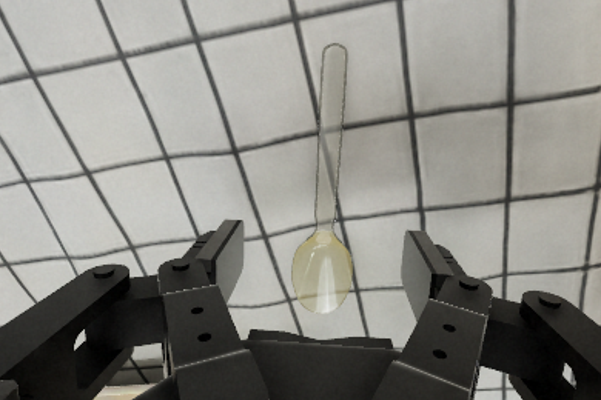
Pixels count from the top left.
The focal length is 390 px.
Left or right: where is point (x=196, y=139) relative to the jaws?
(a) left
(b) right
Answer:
a
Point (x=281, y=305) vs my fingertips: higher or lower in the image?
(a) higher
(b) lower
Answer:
b
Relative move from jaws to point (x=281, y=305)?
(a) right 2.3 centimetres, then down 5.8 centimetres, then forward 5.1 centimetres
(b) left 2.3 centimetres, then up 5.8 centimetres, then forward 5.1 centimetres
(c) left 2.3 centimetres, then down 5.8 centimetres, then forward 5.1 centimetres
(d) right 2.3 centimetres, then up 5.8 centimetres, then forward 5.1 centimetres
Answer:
c
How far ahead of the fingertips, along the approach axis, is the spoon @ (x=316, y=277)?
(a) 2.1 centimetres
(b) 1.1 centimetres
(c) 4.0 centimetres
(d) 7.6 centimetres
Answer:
c
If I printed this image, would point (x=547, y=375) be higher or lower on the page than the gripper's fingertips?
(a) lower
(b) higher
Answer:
a
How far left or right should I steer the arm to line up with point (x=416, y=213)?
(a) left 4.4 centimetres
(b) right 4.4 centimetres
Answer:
b
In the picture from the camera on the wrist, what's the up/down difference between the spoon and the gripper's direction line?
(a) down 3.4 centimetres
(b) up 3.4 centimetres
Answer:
a
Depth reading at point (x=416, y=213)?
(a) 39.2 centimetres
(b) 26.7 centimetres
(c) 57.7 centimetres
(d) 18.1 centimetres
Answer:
d
